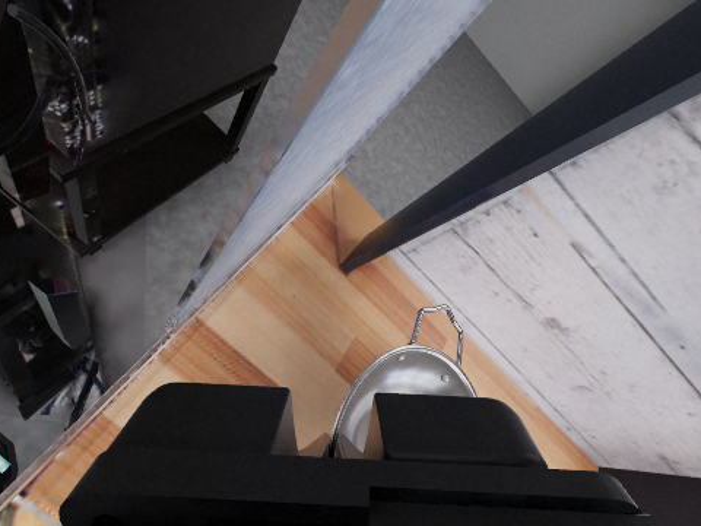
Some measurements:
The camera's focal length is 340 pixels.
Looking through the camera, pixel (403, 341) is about 10.6 inches away.
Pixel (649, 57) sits 5.0 inches from the camera.
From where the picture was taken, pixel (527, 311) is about 10.3 inches away.
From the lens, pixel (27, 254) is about 21.9 inches away.
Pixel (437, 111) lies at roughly 60.2 inches from the camera.
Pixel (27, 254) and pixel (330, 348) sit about 24.6 inches from each other.
